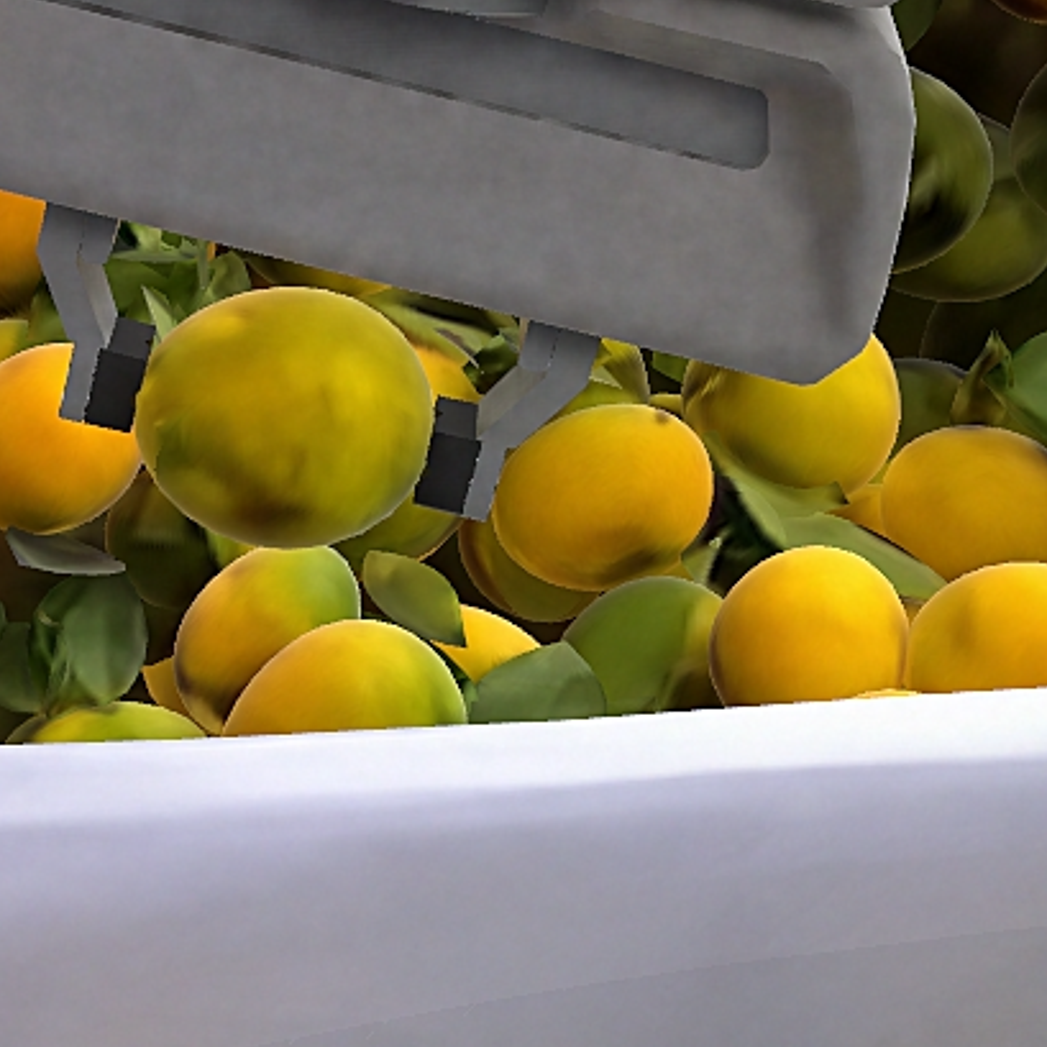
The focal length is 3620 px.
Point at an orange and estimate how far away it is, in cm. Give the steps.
Pixel: (282, 382)
Endpoints: (269, 547), (298, 287)
Span in the image = sqrt((298 - 269)^2 + (547 - 287)^2) = 262 px
True span: about 5.1 cm
Distance = focal length * true span / span in the image = 3620 * 5.1 / 262 = 70.5 cm
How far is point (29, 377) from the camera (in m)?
0.90
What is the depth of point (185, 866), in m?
0.49
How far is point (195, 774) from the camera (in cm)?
49.9
